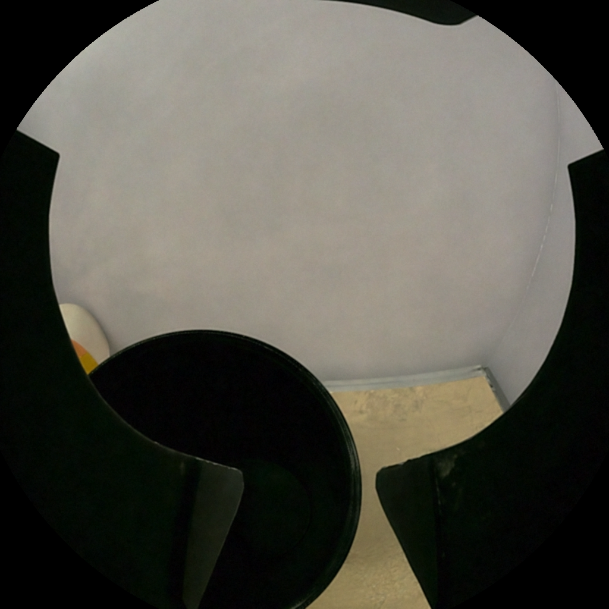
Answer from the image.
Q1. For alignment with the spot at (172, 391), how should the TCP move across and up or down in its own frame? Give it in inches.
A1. Left 5.7 in and down 1.0 in

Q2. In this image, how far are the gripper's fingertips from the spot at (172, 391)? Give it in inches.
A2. 7.8 in

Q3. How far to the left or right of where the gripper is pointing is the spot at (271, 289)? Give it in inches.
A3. Left 2.2 in

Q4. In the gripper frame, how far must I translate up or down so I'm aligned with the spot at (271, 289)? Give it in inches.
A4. Up 3.8 in

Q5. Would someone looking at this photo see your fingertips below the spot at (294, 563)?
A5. No

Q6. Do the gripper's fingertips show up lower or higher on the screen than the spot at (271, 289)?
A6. Lower

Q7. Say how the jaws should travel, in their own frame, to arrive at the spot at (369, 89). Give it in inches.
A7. Right 3.2 in, up 13.5 in and forward 4.4 in

